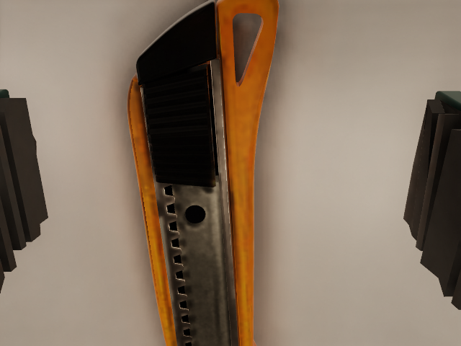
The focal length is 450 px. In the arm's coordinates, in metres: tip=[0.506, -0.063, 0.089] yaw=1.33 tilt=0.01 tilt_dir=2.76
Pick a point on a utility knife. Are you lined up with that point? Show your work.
Utility knife: at (193, 205)
Where the gripper would land: (223, 107)
Gap right in the image: about -0.008 m
Gap up in the image: about -0.027 m
Image right, in the arm's axes = (cos(yaw), sin(yaw)) = (cos(1.33), sin(1.33)) = (0.238, 0.971)
Image up, in the arm's axes = (-sin(yaw), cos(yaw)) = (-0.971, 0.238)
Move = gap right * image right + gap up * image up = -0.008 * (0.238, 0.971) + (-0.027) * (-0.971, 0.238) = (0.024, -0.014) m
New position = tip + move = (0.506, -0.063) + (0.024, -0.014) = (0.530, -0.077) m
Distance to move = sqrt(0.024^2 + (-0.014)^2) = 0.028 m
Lined up (within 0.02 m)? 0.028 >= 0.02, so no
